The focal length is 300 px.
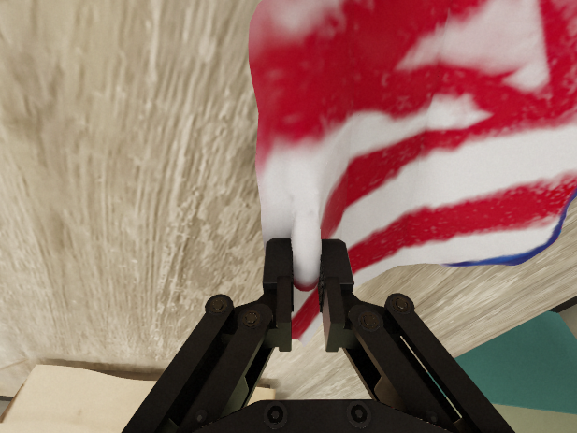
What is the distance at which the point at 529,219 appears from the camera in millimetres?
207

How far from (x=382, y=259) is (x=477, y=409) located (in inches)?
6.45

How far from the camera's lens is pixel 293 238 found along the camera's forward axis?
9.5 cm

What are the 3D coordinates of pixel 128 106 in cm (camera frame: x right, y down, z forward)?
(-8.4, -5.8, 15.9)

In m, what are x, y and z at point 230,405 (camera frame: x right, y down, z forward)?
(-0.013, 0.043, 0.068)

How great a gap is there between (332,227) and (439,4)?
3.94 inches

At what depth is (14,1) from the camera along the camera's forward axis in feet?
0.417

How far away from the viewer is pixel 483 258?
238 mm

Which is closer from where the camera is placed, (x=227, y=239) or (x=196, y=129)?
(x=196, y=129)

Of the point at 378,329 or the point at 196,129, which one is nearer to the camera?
the point at 378,329

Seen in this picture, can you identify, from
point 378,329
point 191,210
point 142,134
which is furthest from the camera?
point 191,210

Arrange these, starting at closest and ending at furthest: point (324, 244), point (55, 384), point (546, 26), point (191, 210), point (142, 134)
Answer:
point (324, 244)
point (546, 26)
point (142, 134)
point (191, 210)
point (55, 384)

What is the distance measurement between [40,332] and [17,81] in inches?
12.09

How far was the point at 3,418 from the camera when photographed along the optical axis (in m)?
0.333

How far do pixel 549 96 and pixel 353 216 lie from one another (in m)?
0.109

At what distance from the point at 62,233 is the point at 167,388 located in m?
0.215

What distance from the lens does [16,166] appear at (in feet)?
0.605

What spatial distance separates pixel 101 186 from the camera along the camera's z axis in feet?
0.642

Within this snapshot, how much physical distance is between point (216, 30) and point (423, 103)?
10.0cm

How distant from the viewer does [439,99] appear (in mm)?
148

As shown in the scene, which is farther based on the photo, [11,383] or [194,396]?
[11,383]

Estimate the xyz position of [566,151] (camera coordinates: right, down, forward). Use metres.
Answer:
(0.154, -0.036, 0.170)

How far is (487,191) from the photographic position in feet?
0.621
